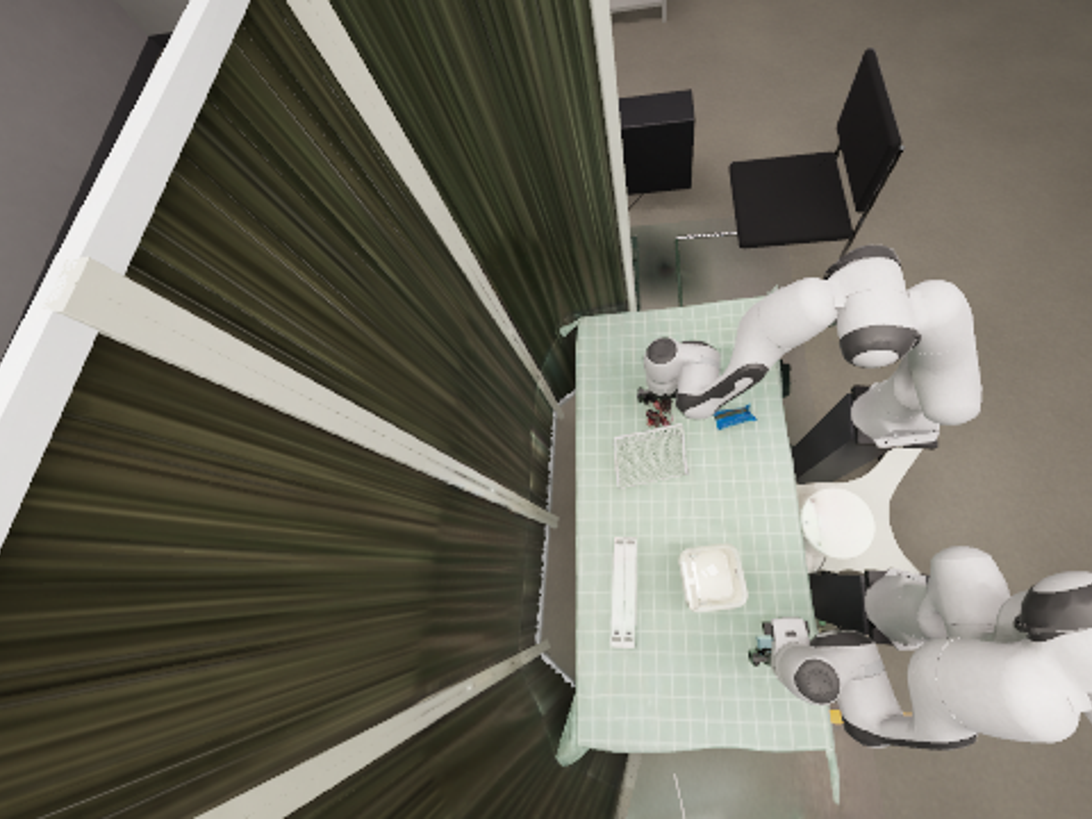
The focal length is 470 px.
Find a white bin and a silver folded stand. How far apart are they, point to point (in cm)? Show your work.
White bin: pixel (699, 567), depth ~ 124.4 cm
Silver folded stand: pixel (626, 567), depth ~ 125.3 cm
Gap across the image ~ 19.4 cm
Depth gap = 125.3 - 124.4 = 0.9 cm
Straight-line distance = sqrt(gap across the image**2 + depth gap**2) = sqrt(19.4**2 + 0.9**2) = 19.4 cm
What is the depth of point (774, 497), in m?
1.284
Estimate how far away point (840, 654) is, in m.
0.821
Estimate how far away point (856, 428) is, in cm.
130.2
